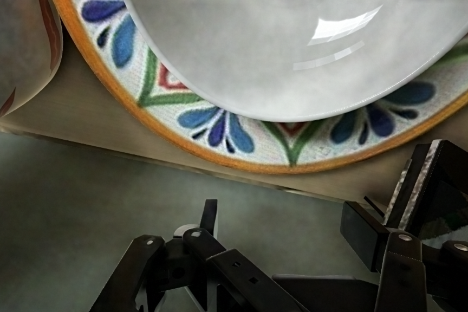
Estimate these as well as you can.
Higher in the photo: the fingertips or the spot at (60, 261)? In the photo, the fingertips appear higher than the spot at (60, 261).
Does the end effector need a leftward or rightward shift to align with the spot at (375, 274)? I'd say right.
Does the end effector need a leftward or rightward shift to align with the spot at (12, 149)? I'd say left.
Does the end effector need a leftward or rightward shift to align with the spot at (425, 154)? I'd say right.
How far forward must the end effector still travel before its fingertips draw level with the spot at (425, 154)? About 2.5 cm, forward only.
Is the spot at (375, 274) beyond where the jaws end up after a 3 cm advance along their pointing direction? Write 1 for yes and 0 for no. 0
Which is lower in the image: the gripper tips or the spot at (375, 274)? In the image, the spot at (375, 274) appears lower than the gripper tips.
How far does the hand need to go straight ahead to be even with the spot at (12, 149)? Something like 6.5 cm.
